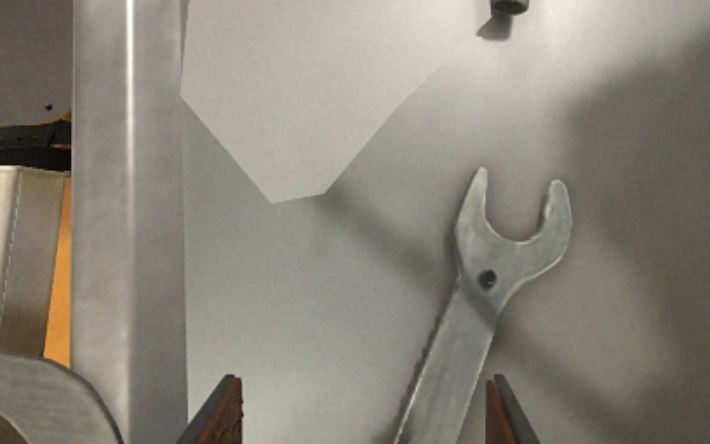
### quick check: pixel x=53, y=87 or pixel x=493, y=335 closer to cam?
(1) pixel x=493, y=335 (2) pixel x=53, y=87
1

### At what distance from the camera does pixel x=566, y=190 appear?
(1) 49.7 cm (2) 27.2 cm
2

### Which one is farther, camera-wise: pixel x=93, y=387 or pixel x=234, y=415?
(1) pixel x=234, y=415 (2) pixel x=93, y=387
2

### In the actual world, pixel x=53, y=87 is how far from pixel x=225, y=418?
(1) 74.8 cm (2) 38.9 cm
1

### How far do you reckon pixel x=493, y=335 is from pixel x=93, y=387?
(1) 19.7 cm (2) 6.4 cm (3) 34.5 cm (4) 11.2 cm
1

